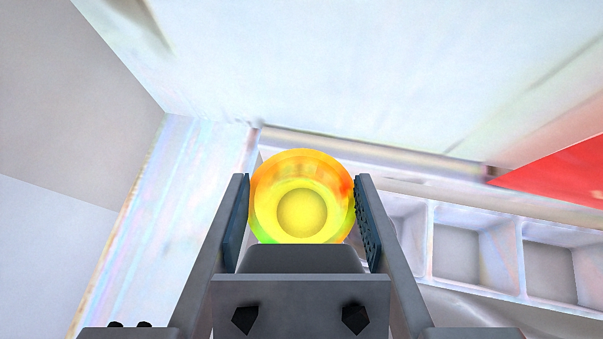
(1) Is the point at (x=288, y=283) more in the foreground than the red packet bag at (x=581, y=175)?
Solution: yes
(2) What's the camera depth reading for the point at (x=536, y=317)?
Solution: ~33.5 cm
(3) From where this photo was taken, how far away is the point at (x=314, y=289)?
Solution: ~4.1 cm
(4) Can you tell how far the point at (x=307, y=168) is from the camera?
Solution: ~17.0 cm
